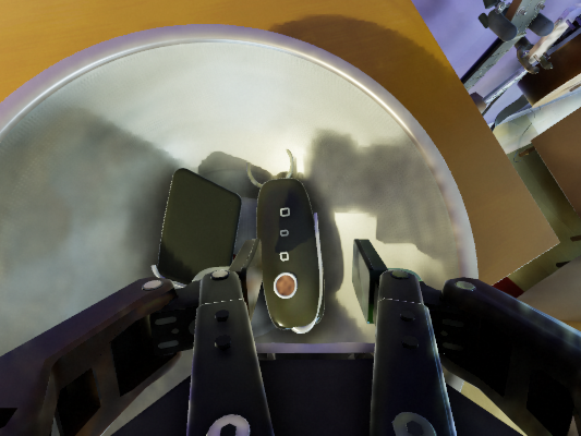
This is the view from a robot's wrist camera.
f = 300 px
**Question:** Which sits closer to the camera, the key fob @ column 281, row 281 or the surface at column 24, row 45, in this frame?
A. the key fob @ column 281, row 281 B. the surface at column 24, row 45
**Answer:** A

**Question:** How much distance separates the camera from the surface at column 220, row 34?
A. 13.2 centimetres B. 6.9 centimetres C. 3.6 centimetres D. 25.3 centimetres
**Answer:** A

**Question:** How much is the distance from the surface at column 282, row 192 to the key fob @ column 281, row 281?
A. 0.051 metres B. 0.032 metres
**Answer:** A

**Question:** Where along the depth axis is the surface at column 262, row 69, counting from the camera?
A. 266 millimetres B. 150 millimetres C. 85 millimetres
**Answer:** B

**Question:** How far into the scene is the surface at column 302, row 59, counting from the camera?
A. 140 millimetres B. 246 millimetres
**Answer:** A

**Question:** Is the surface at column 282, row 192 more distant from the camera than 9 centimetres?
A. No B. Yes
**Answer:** B

